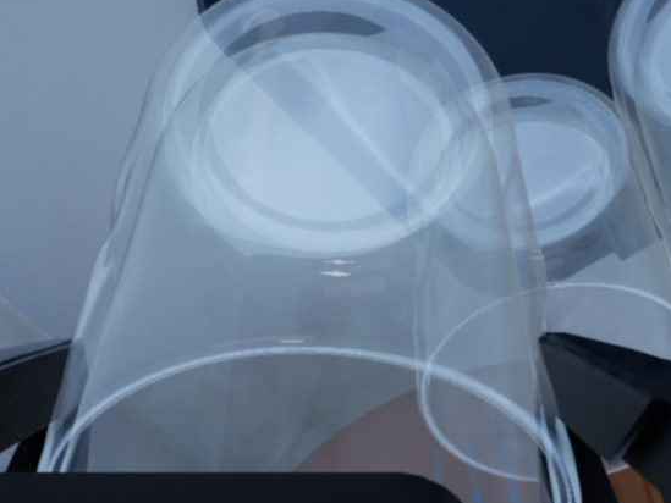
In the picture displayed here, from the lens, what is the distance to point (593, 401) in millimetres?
117

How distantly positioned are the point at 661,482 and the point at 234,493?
1.80 inches

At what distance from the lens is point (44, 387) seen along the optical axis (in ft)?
0.435

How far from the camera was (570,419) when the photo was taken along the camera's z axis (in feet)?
0.417

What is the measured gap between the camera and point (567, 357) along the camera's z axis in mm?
128

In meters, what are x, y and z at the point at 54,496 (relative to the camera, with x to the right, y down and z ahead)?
(-0.019, 0.017, 0.075)

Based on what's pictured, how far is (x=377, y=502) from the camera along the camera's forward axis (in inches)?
2.92

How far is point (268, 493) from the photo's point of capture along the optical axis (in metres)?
0.075

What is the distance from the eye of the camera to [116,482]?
3.03 inches

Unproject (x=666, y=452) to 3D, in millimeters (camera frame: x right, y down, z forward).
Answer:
(30, 18, 100)

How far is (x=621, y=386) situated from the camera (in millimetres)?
106

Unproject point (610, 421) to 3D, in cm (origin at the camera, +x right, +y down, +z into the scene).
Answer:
(2.8, 1.7, 11.0)

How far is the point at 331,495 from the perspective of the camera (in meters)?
0.075

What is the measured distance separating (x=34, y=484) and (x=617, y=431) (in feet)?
0.188
